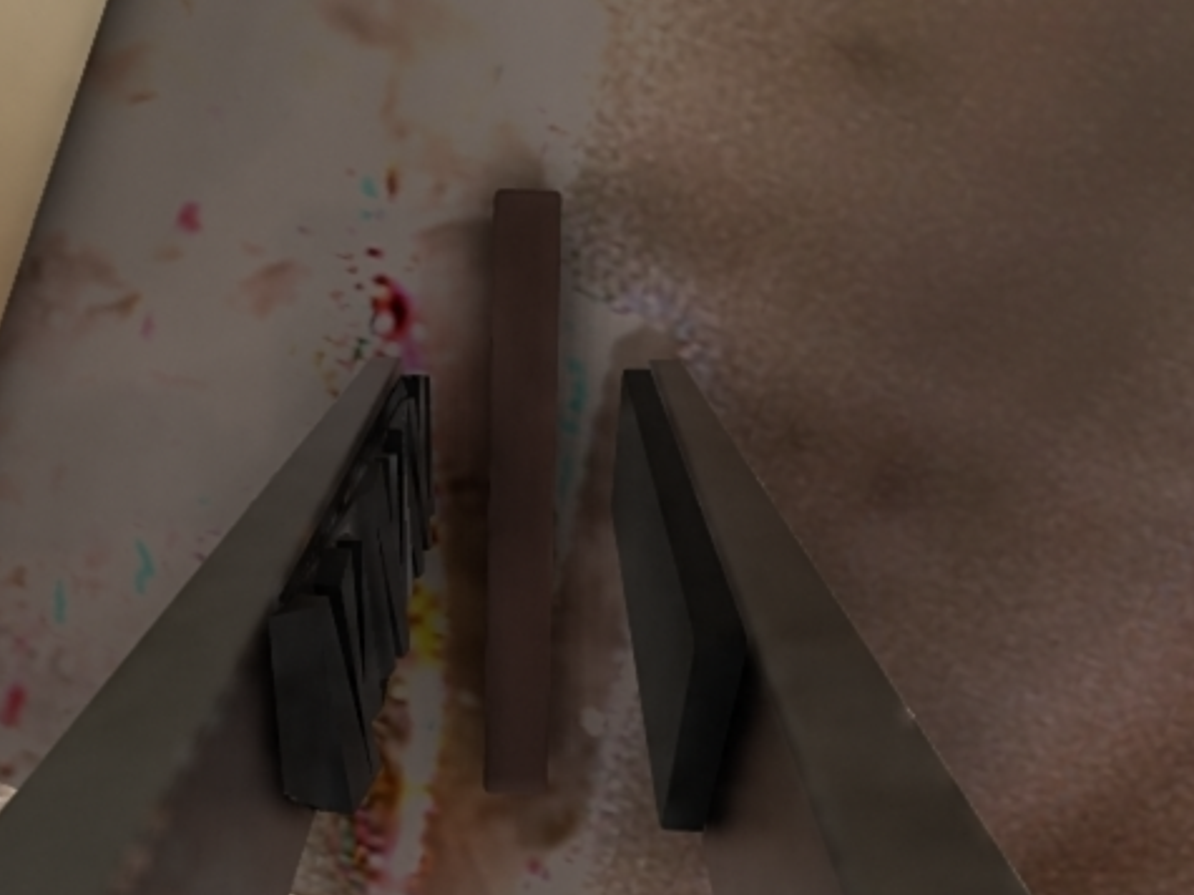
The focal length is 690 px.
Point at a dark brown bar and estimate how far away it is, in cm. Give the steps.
Position in the image: (536, 240)
Edges: (517, 794), (528, 189)
Apparent size = √((528 - 517)² + (794 - 189)²) = 605 px
True size ≈ 8.2 cm
Distance = focal length · true size / apparent size = 690 · 8.2 / 605 = 9.4 cm
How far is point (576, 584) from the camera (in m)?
0.105
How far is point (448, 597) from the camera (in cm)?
10.6
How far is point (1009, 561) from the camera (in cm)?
10.2
